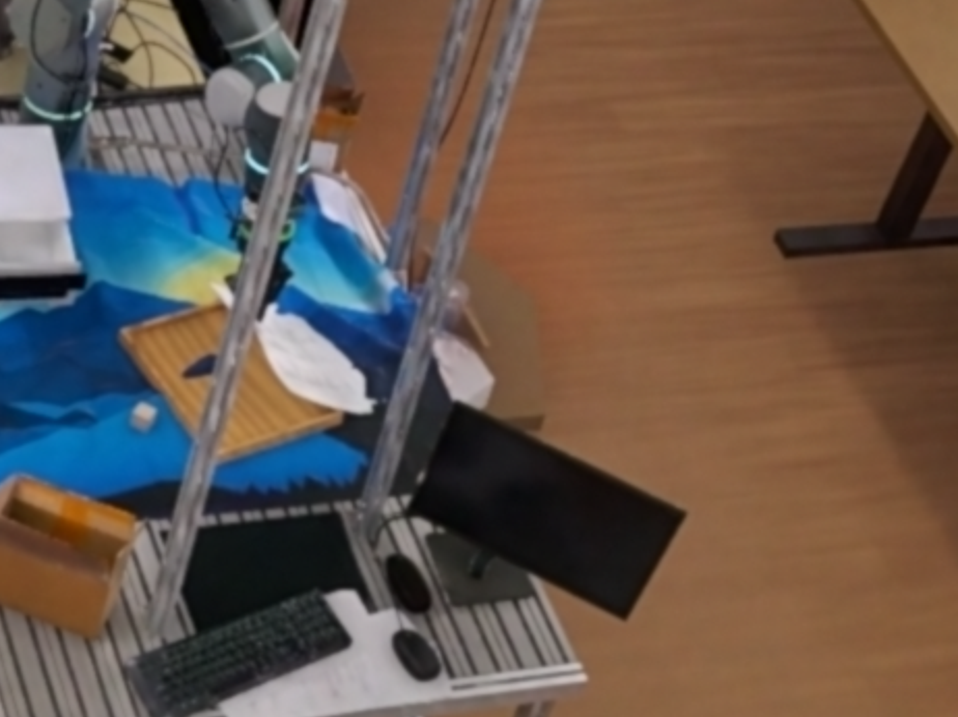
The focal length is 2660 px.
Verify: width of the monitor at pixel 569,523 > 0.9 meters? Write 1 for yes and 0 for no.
0
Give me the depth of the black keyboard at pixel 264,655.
4.15 meters.
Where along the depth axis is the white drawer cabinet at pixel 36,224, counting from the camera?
4.62 meters.
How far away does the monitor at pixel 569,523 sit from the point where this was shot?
4.19 meters.
